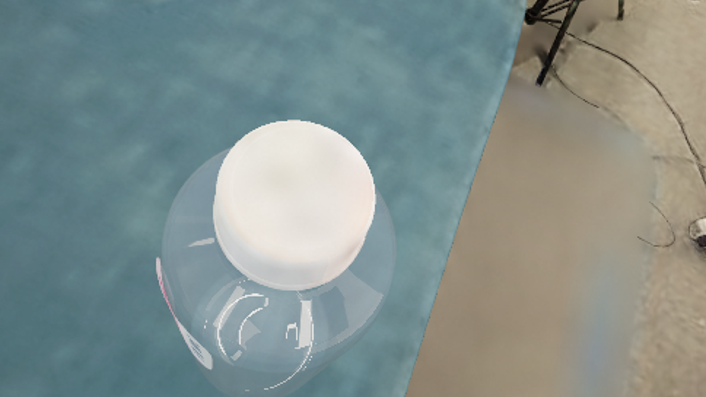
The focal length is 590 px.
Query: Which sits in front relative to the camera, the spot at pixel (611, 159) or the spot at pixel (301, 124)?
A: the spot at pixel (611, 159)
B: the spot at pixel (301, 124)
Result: B
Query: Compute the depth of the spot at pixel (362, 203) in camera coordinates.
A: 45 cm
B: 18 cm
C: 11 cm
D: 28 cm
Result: C
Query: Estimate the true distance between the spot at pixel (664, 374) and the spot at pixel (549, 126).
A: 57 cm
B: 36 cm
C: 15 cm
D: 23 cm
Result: A
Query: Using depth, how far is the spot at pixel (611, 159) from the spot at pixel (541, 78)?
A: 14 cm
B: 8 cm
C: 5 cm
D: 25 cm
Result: D
